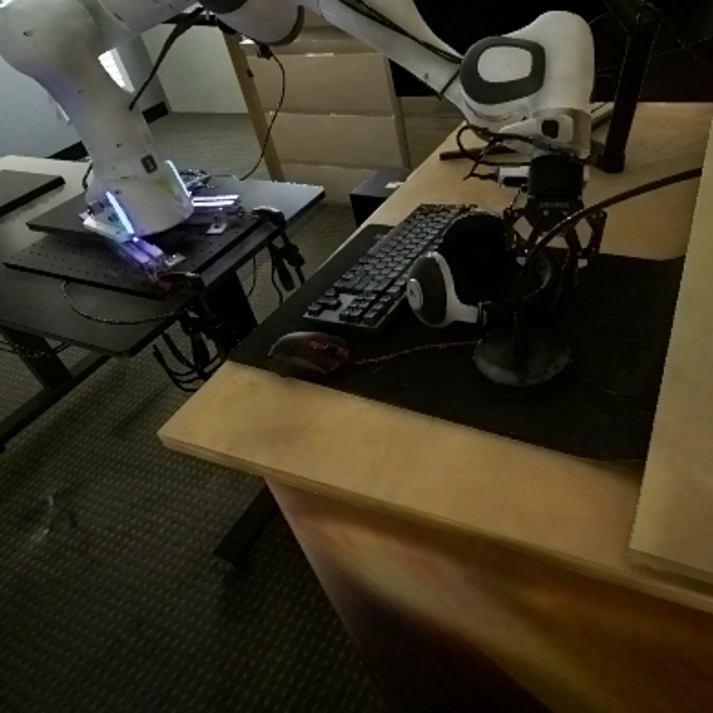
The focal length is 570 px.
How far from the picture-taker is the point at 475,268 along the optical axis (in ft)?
2.78

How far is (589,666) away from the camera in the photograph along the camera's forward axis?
2.096 feet

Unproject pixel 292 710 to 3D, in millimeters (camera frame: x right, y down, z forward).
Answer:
(-121, 720, 1188)

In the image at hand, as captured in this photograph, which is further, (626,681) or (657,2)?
(657,2)

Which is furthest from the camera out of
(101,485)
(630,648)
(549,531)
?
(101,485)

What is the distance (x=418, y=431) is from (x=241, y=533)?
0.94 metres

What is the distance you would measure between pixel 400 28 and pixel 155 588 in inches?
53.57

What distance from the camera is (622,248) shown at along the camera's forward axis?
84.8 cm

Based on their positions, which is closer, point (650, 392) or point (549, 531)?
point (549, 531)

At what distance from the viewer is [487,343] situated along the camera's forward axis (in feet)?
2.33

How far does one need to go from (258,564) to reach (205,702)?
311 mm

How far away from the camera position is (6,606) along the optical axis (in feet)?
5.14

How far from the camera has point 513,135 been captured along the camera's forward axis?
678 millimetres

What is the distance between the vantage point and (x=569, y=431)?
1.972 ft

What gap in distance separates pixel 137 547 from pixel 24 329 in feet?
2.44

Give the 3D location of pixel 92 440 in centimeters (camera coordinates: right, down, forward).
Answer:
(-83.0, 27.2, 198.5)

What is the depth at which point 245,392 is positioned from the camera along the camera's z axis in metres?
0.78
